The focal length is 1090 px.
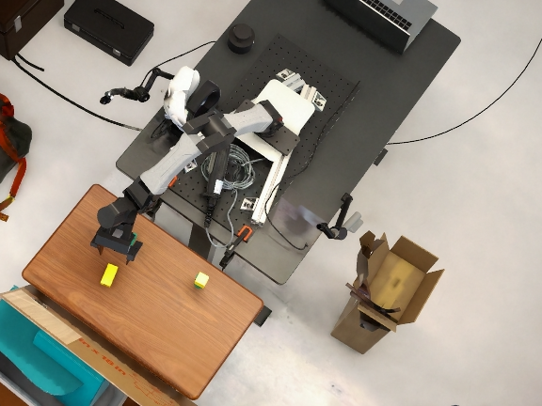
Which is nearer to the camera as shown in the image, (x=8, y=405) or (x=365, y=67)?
(x=8, y=405)

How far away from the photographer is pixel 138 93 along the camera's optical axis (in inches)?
120.59

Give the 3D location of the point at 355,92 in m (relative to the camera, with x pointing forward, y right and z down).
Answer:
(3.307, 0.254, -0.334)

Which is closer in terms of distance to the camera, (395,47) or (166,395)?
(166,395)

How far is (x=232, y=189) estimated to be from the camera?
315.0 cm

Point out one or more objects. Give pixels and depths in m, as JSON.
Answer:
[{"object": "headset", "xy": [184, 75], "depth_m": 3.093}, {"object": "wooden veneer", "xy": [34, 309], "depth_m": 2.928}, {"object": "enabling switch", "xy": [213, 171], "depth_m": 3.109}, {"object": "carton", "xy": [398, 275], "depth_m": 3.471}]

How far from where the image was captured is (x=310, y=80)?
3.300 metres

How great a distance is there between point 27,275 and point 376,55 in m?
1.248

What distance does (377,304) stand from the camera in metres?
3.430

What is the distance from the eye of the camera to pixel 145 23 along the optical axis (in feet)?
13.297

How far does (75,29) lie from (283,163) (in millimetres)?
1284

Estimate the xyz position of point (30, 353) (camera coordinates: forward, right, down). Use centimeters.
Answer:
(294.8, -65.3, 41.0)

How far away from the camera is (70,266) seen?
304.1cm

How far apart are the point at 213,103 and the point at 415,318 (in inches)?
35.16

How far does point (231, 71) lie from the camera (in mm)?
3284

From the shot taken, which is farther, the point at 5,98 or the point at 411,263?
the point at 5,98

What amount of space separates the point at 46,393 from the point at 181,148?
832 mm

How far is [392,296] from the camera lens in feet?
11.305
